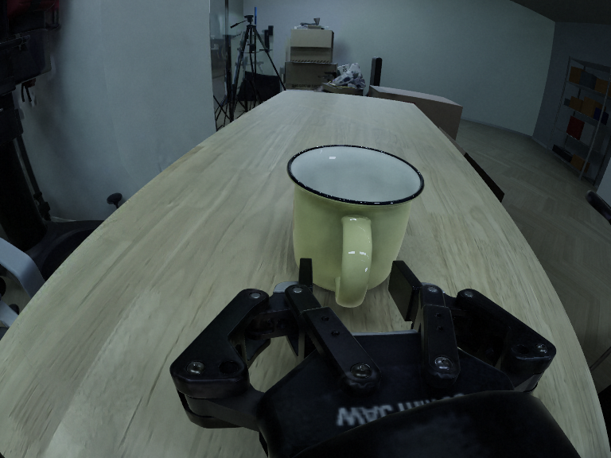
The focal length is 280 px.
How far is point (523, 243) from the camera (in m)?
0.264
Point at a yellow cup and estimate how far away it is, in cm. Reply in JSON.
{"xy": [364, 189], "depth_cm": 23.8}
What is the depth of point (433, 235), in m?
0.271
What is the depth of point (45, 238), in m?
0.856
